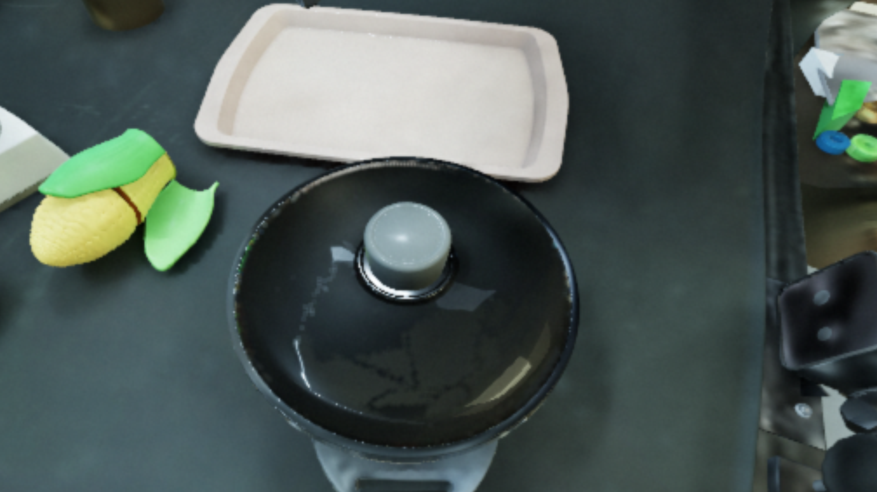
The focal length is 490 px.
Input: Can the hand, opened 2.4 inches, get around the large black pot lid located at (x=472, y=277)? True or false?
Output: False
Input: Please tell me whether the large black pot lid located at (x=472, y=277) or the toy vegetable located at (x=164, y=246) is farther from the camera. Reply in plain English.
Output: the toy vegetable
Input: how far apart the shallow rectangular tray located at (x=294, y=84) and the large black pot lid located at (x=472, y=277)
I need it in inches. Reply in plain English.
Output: About 9.2 inches, straight-line.
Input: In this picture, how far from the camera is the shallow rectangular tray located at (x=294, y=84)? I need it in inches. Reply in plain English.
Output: 12.8 inches, roughly.
